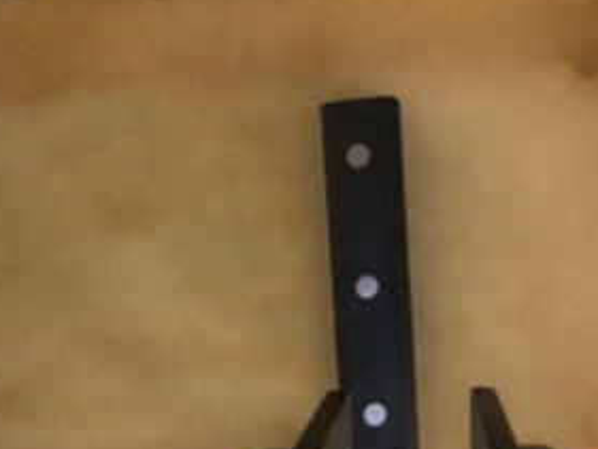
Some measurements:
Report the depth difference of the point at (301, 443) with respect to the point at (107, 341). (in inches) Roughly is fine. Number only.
-4
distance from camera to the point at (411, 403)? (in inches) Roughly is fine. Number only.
5
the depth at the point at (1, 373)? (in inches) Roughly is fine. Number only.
8
